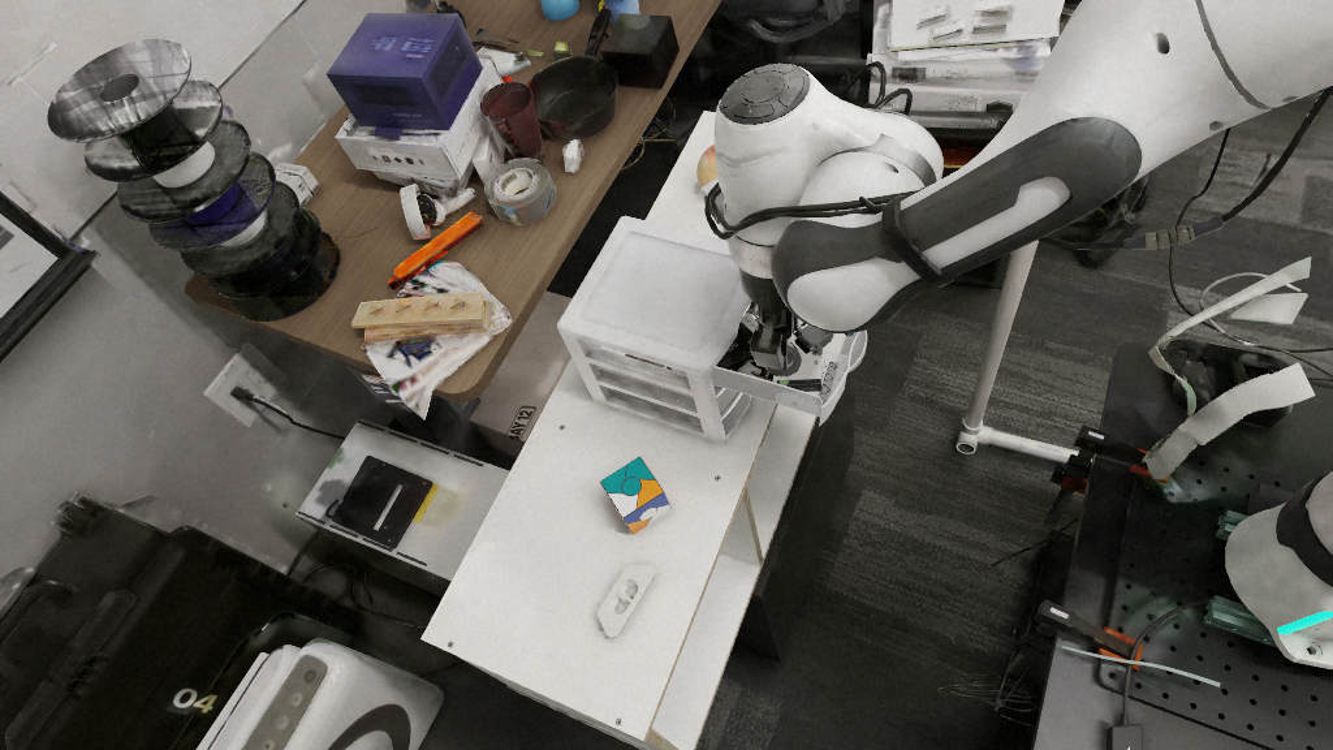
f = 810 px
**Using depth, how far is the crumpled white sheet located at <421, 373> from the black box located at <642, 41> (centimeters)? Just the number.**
72

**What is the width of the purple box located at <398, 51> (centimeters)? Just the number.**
24

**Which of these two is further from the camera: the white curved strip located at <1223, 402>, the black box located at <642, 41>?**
black box

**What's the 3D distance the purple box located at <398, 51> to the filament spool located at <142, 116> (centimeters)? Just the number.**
39

